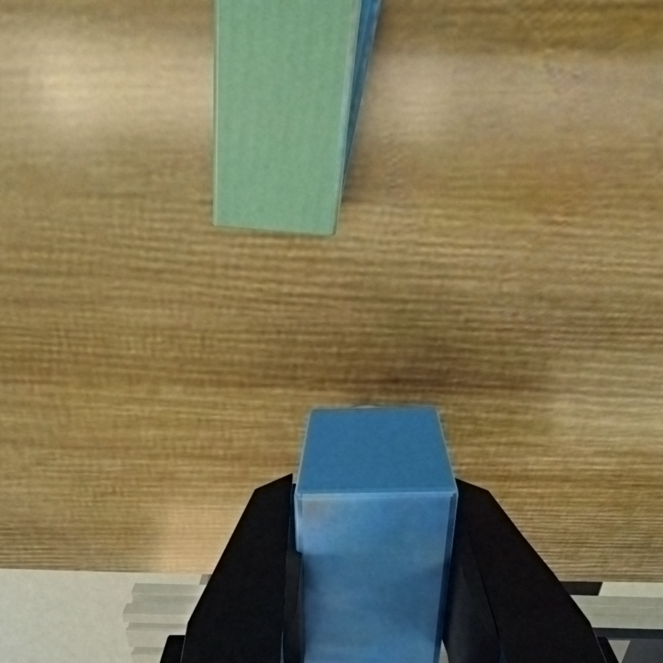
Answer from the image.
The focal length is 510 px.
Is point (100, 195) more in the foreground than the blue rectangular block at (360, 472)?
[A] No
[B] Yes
A
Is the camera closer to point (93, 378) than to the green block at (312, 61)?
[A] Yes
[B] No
B
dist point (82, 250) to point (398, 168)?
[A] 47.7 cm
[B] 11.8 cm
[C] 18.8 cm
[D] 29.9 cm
B
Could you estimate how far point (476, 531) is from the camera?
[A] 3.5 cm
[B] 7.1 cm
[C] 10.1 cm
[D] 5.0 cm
C
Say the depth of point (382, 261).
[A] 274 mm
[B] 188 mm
B
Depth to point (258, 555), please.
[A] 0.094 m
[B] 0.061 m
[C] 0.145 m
A
